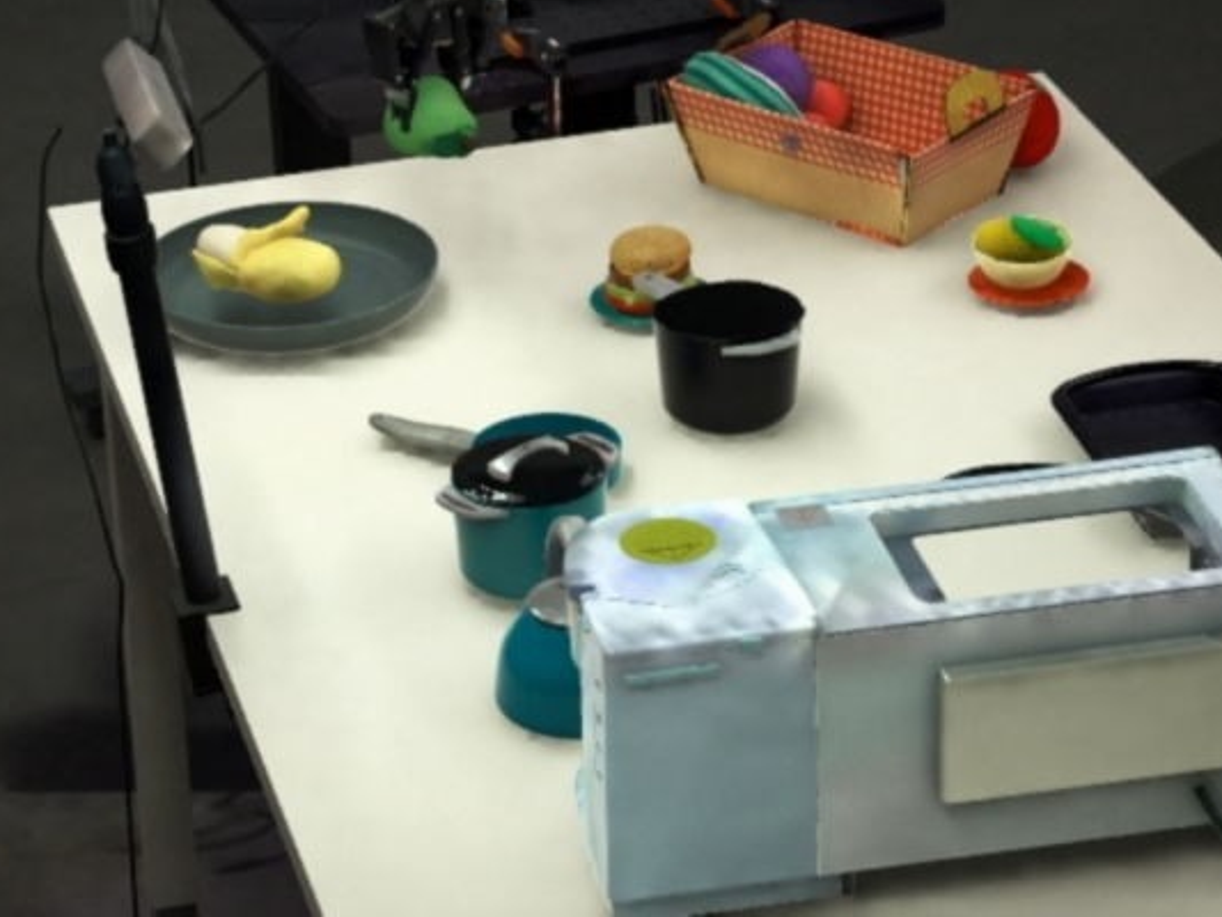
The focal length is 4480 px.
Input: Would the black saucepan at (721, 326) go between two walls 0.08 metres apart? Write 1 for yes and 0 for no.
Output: 0
